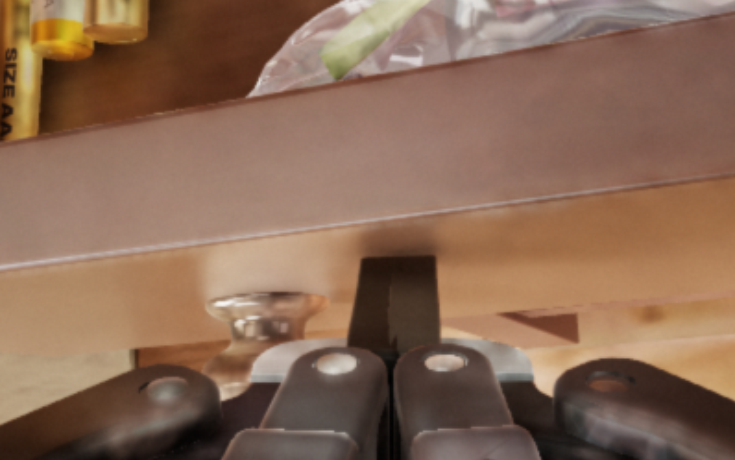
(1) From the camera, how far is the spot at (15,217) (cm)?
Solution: 17.6
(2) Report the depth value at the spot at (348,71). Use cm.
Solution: 18.9
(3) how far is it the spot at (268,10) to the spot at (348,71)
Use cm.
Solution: 7.3
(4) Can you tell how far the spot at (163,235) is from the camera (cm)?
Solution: 16.4
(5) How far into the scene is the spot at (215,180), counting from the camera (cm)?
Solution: 16.2
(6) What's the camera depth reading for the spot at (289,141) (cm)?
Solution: 15.8
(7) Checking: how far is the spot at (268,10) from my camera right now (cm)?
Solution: 25.5
